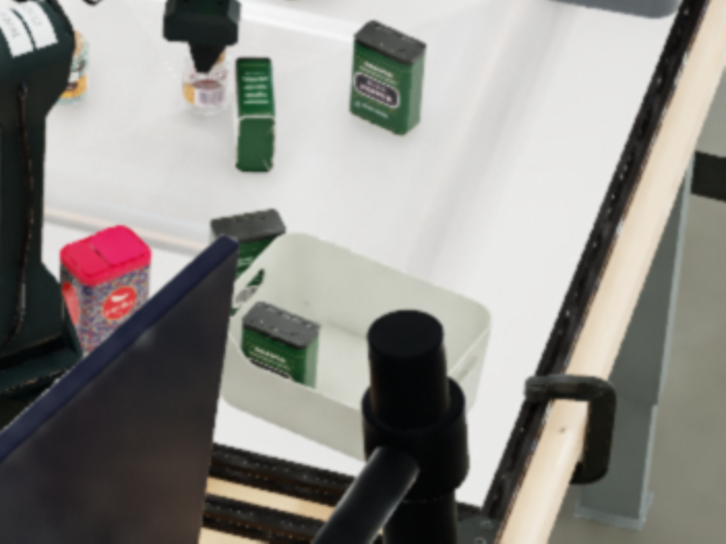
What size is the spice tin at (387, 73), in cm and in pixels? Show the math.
Physical span ~ 8.9 cm
Edge pixels: (383, 130), (391, 26)
Apparent span = sqrt((391 - 383)**2 + (130 - 26)**2) = 104 px
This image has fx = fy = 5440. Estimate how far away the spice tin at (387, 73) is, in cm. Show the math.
Distance = focal length * physical span / apparent span = 5440 * 8.9 / 104 = 465.5 cm
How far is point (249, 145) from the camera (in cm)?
447.9
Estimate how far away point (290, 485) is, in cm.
419.3
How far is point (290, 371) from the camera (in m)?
4.22
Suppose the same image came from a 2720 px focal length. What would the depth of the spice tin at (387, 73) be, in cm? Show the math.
Distance = focal length * physical span / apparent span = 2720 * 8.9 / 104 = 232.8 cm
